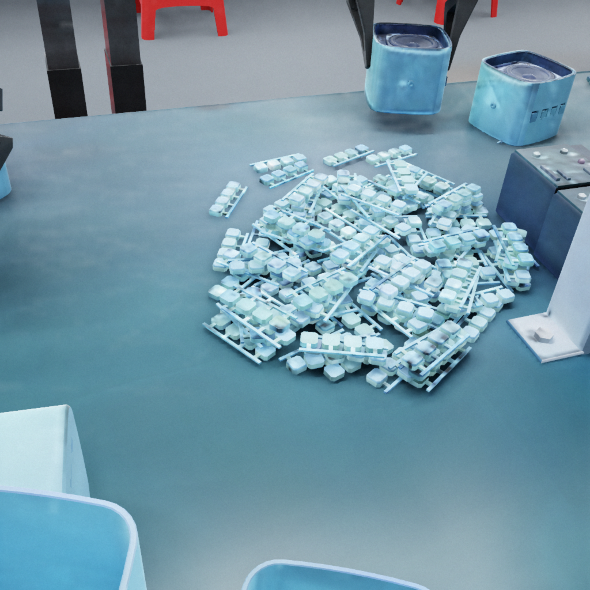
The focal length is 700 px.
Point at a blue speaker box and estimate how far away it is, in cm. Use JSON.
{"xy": [416, 61], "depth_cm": 64.1}
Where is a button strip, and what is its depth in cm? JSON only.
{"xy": [234, 188], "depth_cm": 58.2}
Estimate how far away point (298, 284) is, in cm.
49.1
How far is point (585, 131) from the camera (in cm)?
71.5
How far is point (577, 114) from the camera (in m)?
0.746
